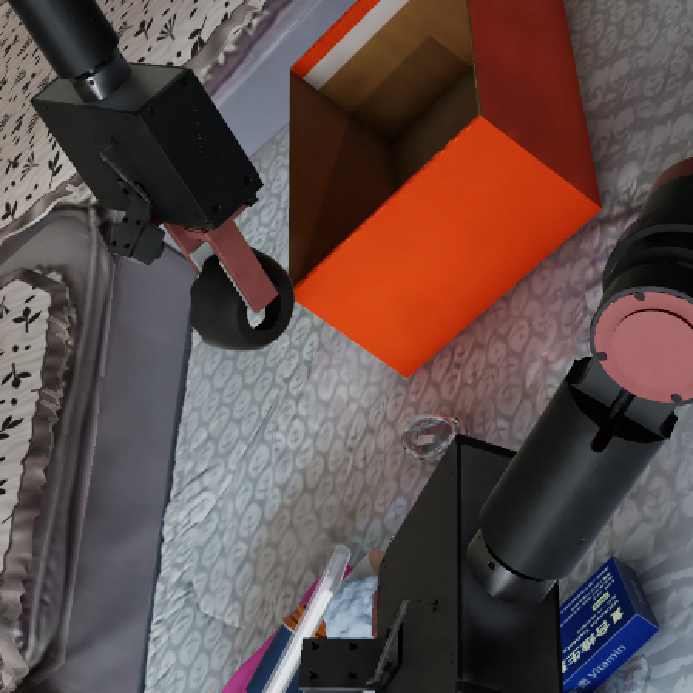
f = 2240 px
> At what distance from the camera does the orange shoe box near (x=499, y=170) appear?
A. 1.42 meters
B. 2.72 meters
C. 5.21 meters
A
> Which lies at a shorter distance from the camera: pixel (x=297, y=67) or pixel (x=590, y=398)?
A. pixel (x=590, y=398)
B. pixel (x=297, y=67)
A
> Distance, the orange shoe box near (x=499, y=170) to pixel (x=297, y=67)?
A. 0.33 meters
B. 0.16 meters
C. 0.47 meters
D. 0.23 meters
A
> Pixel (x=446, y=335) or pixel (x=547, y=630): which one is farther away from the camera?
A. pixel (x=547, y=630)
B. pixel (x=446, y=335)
B
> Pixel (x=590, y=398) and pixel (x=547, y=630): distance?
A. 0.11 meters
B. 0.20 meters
A
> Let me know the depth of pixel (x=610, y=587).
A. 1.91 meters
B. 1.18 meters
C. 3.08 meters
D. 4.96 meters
B
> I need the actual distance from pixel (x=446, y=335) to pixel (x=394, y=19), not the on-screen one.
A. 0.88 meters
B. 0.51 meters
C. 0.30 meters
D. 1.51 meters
C
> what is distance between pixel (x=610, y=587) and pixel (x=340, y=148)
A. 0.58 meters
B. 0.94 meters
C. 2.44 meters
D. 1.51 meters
A
